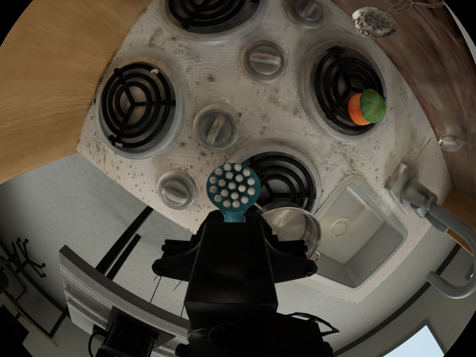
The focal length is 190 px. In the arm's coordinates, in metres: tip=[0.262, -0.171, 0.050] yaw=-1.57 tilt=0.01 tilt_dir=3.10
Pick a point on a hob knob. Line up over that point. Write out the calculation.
Hob knob: pixel (175, 193)
Going straight down, the gripper lands at: (235, 194)
Error right in the picture ≈ -0.074 m
Error up in the picture ≈ 0.001 m
Picture right, in the arm's axes = (cos(yaw), sin(yaw)) = (cos(-1.57), sin(-1.57)) = (0.001, -1.000)
Picture up, in the arm's axes = (-sin(yaw), cos(yaw)) = (1.000, 0.001)
Move = error right × picture right + error up × picture up = -0.074 × (0.001, -1.000) + 0.001 × (1.000, 0.001) = (0.001, 0.074) m
New position = tip + move = (0.262, -0.171) + (0.001, 0.074) = (0.263, -0.097) m
Distance to move = √(0.001² + 0.074²) = 0.074 m
Lined up to begin with (within 0.02 m)? 0.074 ≥ 0.02, so no
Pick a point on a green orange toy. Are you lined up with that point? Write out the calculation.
Green orange toy: pixel (363, 112)
Going straight down, the gripper lands at: (235, 194)
Error right in the picture ≈ 0.128 m
Error up in the picture ≈ 0.101 m
Picture right, in the arm's axes = (cos(yaw), sin(yaw)) = (cos(-1.57), sin(-1.57)) = (0.001, -1.000)
Picture up, in the arm's axes = (-sin(yaw), cos(yaw)) = (1.000, 0.001)
Move = error right × picture right + error up × picture up = 0.128 × (0.001, -1.000) + 0.101 × (1.000, 0.001) = (0.101, -0.128) m
New position = tip + move = (0.262, -0.171) + (0.101, -0.128) = (0.363, -0.299) m
Distance to move = √(0.101² + (-0.128)²) = 0.163 m
Lined up (within 0.02 m)? 0.163 ≥ 0.02, so no
